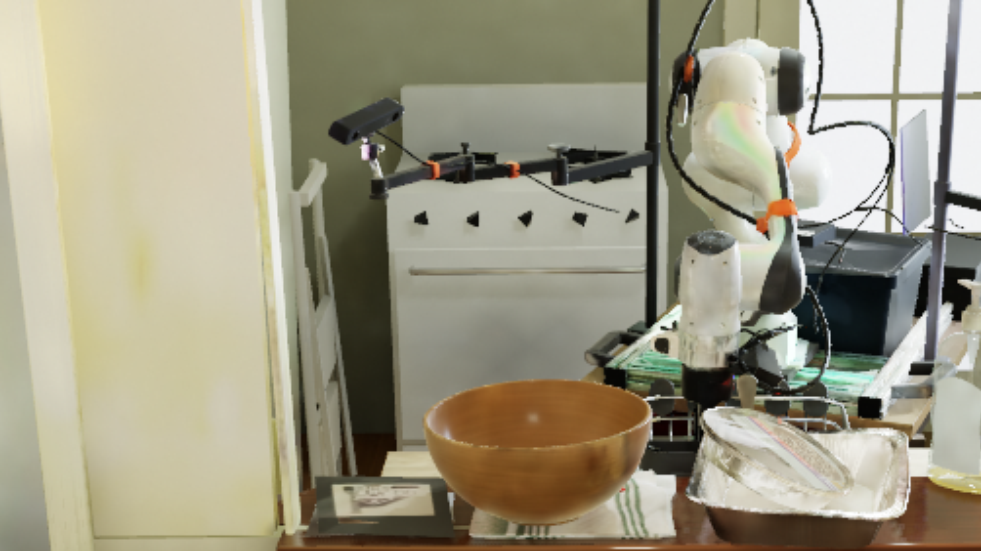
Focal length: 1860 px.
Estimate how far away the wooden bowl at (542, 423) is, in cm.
223.2
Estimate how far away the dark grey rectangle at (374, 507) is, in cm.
233.9
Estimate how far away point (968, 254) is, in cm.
373.5
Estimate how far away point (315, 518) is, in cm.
231.7
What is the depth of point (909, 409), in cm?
321.8
